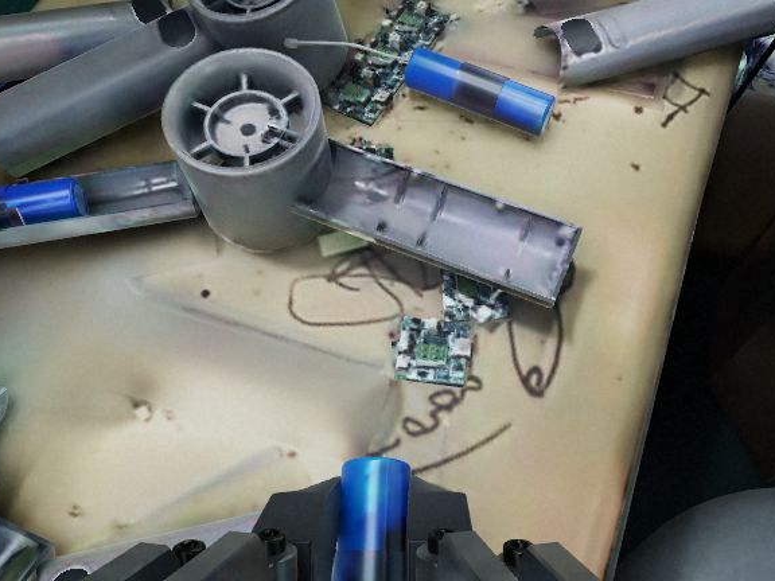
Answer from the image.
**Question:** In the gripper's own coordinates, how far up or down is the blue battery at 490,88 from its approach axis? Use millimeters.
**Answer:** In the gripper's own frame, the vertical correction needed to align with the blue battery at 490,88 is 130 mm up.

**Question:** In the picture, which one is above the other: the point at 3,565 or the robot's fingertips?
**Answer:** In the picture, the robot's fingertips are above the point at 3,565.

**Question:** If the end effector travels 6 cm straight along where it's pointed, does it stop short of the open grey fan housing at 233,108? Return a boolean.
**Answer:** true

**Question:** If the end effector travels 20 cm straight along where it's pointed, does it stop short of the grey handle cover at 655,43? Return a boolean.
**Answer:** false

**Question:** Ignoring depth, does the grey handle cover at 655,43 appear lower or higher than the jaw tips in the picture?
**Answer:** In the picture, the grey handle cover at 655,43 appears higher than the jaw tips.

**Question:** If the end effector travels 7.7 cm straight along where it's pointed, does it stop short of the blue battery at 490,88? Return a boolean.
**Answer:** true

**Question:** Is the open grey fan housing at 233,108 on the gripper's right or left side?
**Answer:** It's left for the open grey fan housing at 233,108.

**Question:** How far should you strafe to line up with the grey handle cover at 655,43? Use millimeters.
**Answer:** Roughly 114 mm to the right for the grey handle cover at 655,43.

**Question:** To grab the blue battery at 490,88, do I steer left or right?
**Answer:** From what I can see, right.

